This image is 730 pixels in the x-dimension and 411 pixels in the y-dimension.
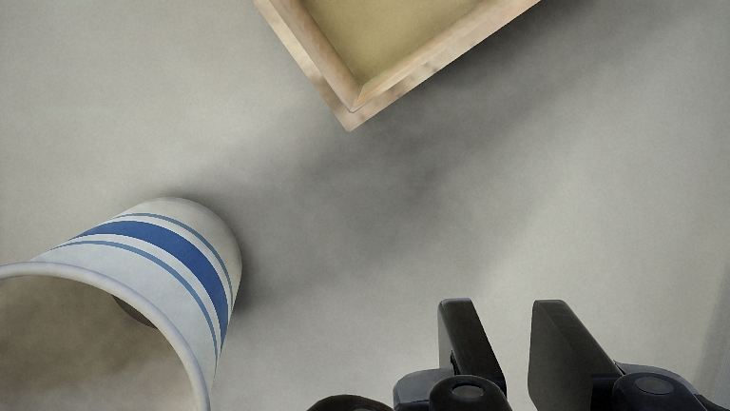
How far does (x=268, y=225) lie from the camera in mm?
335

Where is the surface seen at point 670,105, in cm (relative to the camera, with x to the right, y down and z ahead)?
(11.8, -3.9, 31.1)

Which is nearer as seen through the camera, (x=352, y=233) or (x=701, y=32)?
(x=701, y=32)

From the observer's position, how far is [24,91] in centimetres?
32.4

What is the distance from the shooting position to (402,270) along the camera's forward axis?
0.338 meters

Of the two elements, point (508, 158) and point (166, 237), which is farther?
point (508, 158)

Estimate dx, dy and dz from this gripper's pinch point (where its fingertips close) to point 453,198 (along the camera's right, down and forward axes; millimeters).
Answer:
(8, -32, 155)

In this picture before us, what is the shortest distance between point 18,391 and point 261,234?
0.360 ft

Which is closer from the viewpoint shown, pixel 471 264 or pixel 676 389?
pixel 676 389

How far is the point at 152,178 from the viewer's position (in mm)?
332

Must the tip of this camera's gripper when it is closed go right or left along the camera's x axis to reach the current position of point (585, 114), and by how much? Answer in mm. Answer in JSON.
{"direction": "right", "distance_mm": 58}

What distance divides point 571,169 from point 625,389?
20.5 centimetres

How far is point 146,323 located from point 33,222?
0.064m

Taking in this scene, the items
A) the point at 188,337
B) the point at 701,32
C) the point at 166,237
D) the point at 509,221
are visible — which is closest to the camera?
the point at 188,337

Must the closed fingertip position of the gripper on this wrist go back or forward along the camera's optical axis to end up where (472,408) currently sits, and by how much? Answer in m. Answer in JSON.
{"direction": "back", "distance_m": 0.053}

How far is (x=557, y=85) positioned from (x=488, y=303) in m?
0.095

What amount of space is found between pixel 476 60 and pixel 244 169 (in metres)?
0.102

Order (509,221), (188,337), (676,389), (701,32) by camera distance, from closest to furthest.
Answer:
(676,389) < (188,337) < (701,32) < (509,221)

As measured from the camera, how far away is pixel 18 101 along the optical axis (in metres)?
0.325

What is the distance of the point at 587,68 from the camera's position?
1.013 ft

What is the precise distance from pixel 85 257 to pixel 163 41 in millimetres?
110

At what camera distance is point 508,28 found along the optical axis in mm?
306

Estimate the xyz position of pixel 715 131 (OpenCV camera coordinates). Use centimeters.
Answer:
(13.6, -2.9, 31.4)

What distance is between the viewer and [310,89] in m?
0.317

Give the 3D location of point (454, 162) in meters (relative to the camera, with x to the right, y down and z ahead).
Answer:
(0.036, -0.017, 0.323)

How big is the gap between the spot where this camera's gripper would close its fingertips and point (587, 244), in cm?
17.0

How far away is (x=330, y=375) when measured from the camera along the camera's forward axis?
355mm
